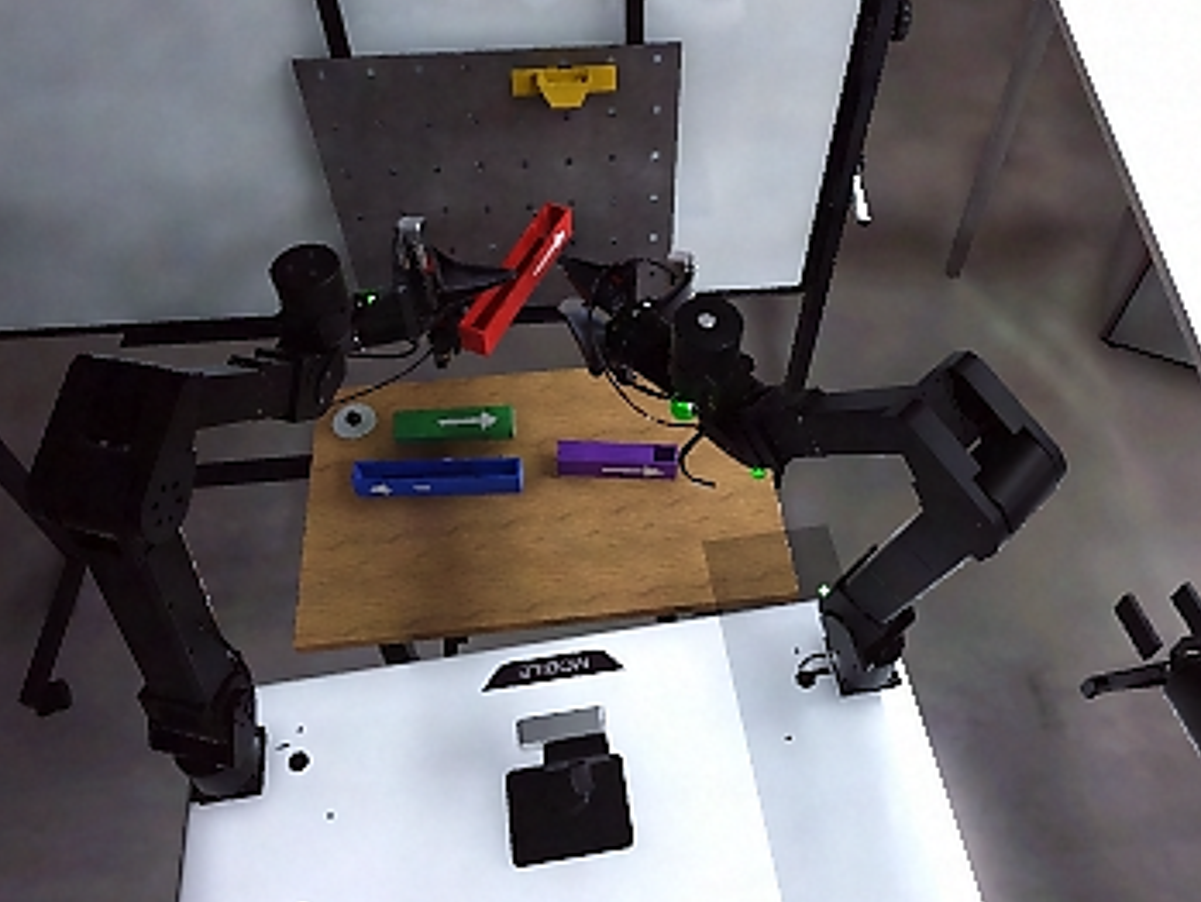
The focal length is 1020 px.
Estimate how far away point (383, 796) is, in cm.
94.4
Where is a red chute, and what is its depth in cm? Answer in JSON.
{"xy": [480, 318], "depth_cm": 99.9}
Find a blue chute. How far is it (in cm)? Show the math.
Position in the image: (449, 469)
Opposite edges: (351, 475), (523, 475)
Size in pixels = 523 - 351 = 172 px
Actual size ~ 20.1 cm
Depth = focal length * actual size / size in pixels = 1020 * 20.1 / 172 = 119.2 cm
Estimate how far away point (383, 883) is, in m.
0.899
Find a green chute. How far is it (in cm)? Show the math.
Position in the image: (483, 421)
Opposite edges: (392, 428), (512, 422)
Size in pixels = sqrt((512 - 392)**2 + (428 - 422)**2) = 120 px
Actual size ~ 14.0 cm
Depth = focal length * actual size / size in pixels = 1020 * 14.0 / 120 = 119.0 cm
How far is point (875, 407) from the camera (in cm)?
75.0
